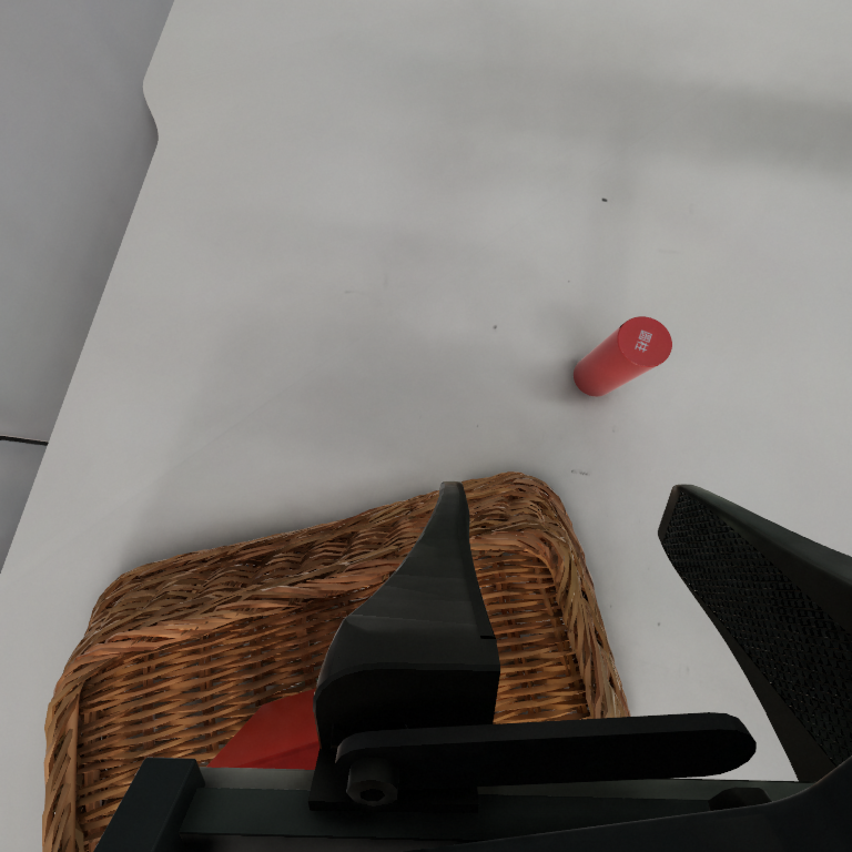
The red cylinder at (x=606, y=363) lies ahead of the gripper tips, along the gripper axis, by 11.2 centimeters.
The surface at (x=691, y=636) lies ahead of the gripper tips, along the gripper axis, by 5.7 centimeters.
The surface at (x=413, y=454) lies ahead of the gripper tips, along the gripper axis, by 12.0 centimeters.
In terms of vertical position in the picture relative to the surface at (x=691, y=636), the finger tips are further up.
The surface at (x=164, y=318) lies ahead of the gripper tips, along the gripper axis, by 17.5 centimeters.
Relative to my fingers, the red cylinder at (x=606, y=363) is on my right.
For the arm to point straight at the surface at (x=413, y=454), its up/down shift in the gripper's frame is 4.7 centimeters down.
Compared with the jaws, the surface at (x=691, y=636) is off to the right.
